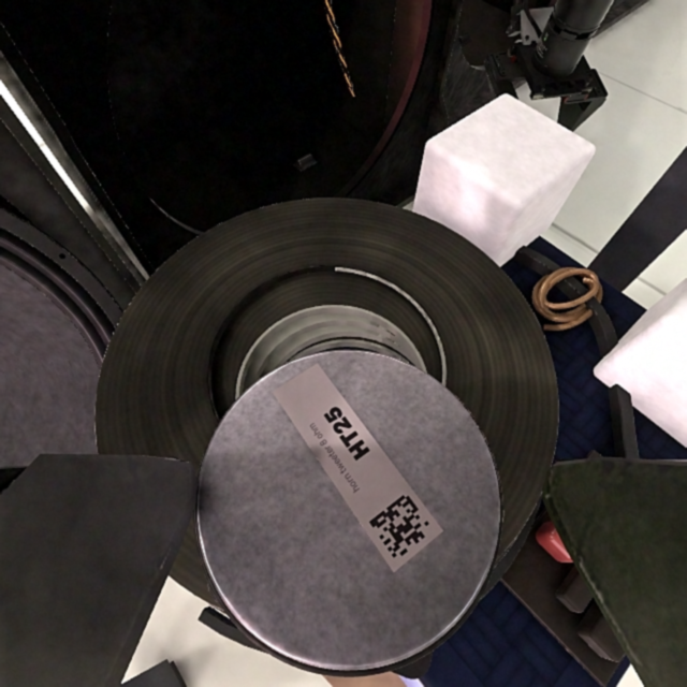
What does the horn tweeter measure across in inches?
Answer:
Roughly 3.0 in.
Work out which of the white foam block @ (501,183) and the horn tweeter is closer to the camera.
Answer:
The horn tweeter.
